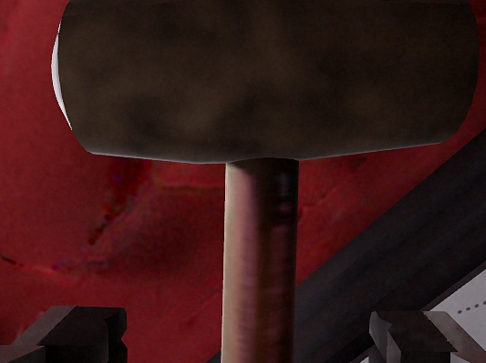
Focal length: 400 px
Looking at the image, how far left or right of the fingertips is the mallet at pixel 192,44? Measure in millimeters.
left by 14
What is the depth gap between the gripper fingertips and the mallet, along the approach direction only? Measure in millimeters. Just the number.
20
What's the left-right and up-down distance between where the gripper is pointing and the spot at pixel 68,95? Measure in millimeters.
left by 49, up by 54
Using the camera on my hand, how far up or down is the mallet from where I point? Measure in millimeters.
up by 67
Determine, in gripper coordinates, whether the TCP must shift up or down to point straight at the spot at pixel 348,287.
down
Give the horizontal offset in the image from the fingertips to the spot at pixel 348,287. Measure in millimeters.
right by 44
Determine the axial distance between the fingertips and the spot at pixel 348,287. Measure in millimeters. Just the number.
89
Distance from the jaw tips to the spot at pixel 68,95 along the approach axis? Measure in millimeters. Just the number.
24
